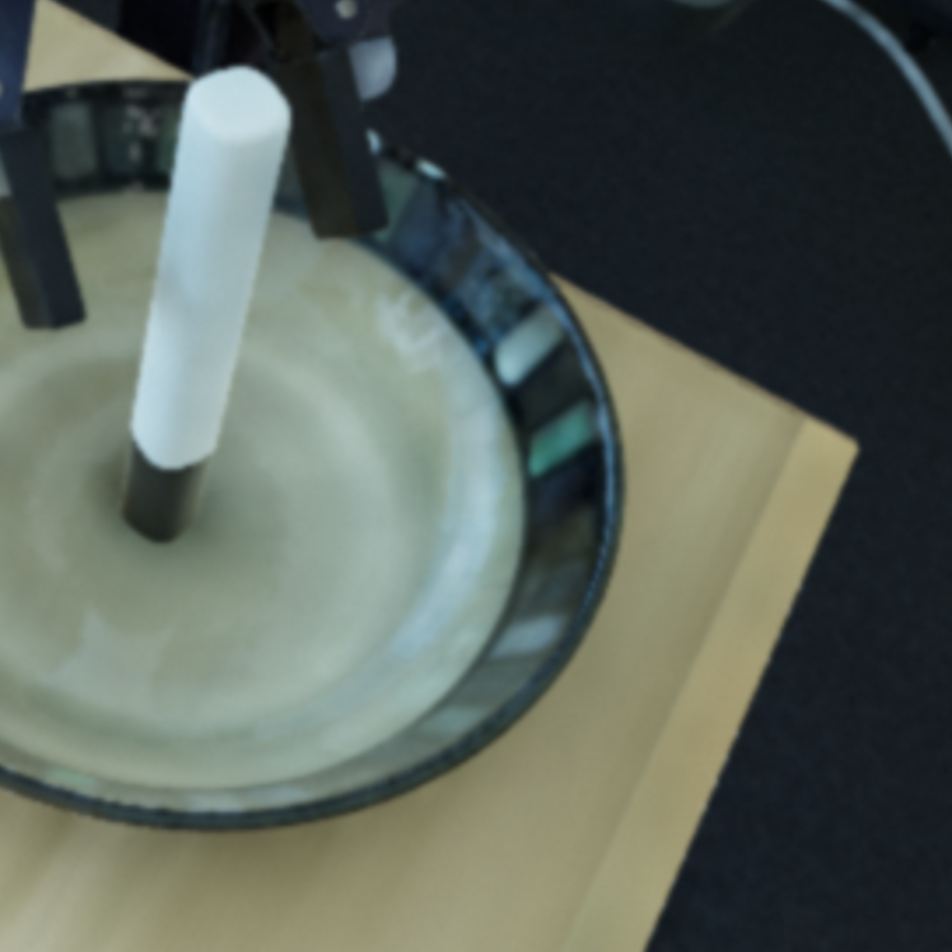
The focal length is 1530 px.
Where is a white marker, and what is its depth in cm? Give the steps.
Location: (183, 414)
Edge pixels: (161, 259), (255, 277)
Size in pixels = sqrt((255 - 161)^2 + (277 - 259)^2) = 96 px
True size ≈ 1.9 cm
Distance = focal length * true size / size in pixels = 1530 * 1.9 / 96 = 30.3 cm
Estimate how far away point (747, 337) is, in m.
1.462
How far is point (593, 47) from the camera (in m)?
1.639
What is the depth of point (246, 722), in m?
0.357
